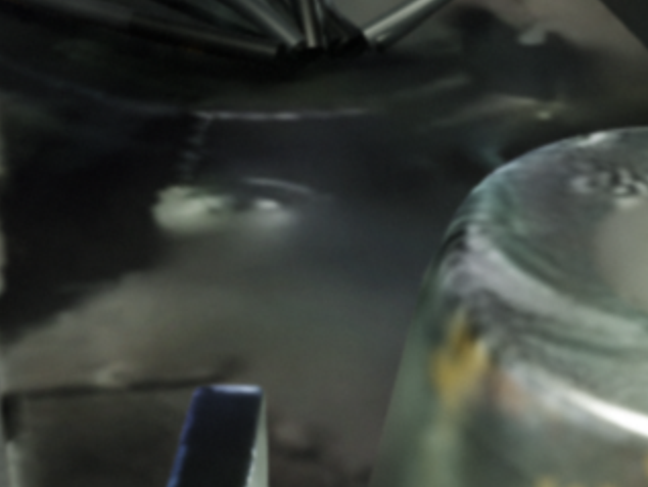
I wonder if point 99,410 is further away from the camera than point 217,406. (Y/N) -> Y
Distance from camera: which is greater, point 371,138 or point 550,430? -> Looks like point 371,138.
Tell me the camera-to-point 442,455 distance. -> Its depth is about 5.8 inches.
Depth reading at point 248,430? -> I'd say 5.6 inches.
